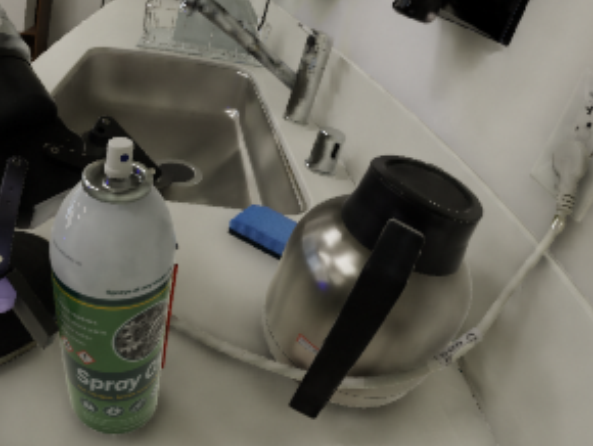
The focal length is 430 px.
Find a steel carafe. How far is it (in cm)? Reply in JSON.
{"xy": [381, 252], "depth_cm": 23.1}
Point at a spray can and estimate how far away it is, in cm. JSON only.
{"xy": [103, 285], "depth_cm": 17.7}
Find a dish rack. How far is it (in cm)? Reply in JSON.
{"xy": [164, 35], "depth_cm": 110.4}
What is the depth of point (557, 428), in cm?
29.7
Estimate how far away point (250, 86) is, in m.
1.021
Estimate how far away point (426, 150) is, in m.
0.503
